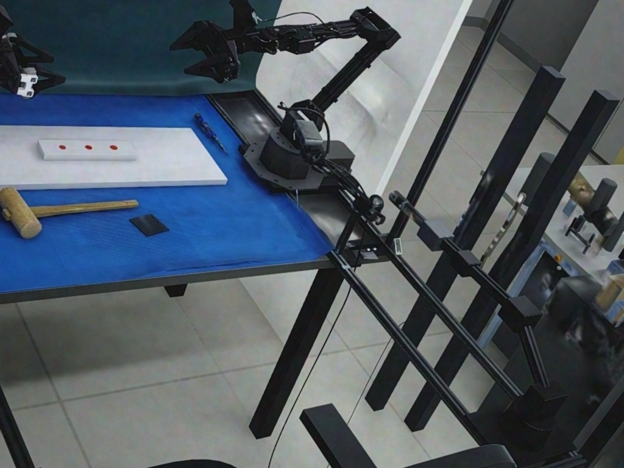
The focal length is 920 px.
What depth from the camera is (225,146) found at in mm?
2359

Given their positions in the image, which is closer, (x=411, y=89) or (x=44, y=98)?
(x=44, y=98)

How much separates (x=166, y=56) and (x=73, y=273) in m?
0.85

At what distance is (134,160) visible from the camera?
2.13 m

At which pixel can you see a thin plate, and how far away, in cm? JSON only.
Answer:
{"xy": [142, 225], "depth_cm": 197.0}

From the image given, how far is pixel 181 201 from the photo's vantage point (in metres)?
2.10

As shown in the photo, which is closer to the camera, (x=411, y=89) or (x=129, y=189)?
(x=129, y=189)

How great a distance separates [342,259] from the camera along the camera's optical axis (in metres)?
2.10

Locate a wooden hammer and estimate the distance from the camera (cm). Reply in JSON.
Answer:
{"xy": [7, 198], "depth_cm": 182.7}

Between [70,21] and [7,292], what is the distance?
824mm

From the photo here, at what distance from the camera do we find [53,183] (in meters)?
1.96

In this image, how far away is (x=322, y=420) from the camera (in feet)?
5.73

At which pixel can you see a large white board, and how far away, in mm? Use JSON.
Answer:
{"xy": [106, 160], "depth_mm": 2095}

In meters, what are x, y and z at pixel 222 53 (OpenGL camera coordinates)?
(-0.192, 0.386, -1.970)

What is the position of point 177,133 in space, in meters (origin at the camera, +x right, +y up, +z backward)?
(-0.336, 0.252, -2.302)

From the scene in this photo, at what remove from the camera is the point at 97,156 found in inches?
81.71

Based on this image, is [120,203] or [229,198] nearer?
[120,203]

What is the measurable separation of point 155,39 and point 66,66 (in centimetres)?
24.1

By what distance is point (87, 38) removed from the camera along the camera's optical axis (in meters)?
2.27

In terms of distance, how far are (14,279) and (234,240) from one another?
512 mm
